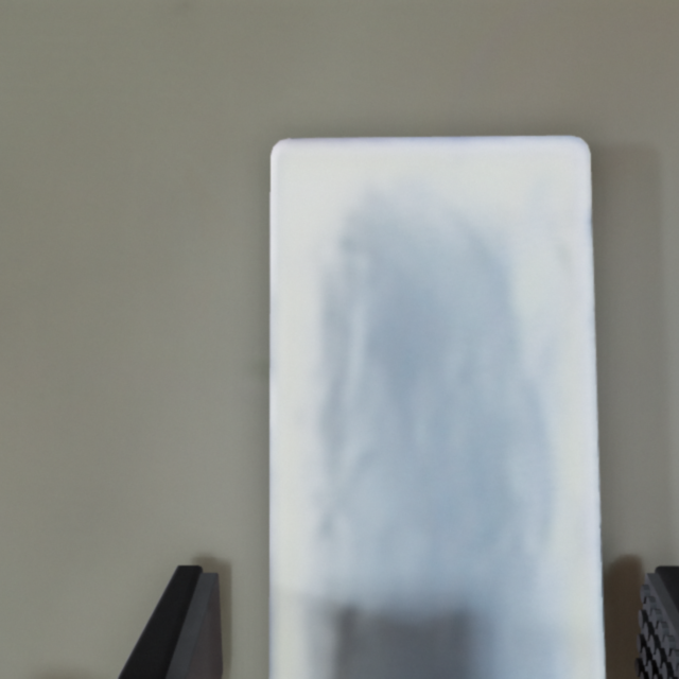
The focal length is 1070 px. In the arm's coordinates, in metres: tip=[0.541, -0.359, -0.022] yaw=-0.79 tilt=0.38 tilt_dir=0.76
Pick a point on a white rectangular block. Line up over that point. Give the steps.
White rectangular block: at (389, 260)
Going straight down, the gripper lands at: (422, 578)
Error right in the picture ≈ -0.007 m
Error up in the picture ≈ 0.060 m
Picture right, in the arm's axes = (cos(yaw), sin(yaw)) = (cos(-0.79), sin(-0.79)) = (0.704, -0.710)
Picture up, in the arm's axes = (-sin(yaw), cos(yaw)) = (0.710, 0.704)
Move = error right · picture right + error up · picture up = -0.007 · (0.704, -0.710) + 0.060 · (0.710, 0.704) = (0.038, 0.047) m
Target = tip + move = (0.541, -0.359) + (0.038, 0.047) = (0.579, -0.312) m
Distance to move = √(0.038² + 0.047²) = 0.060 m
Lined up to begin with (within 0.02 m)? 0.060 ≥ 0.02, so no
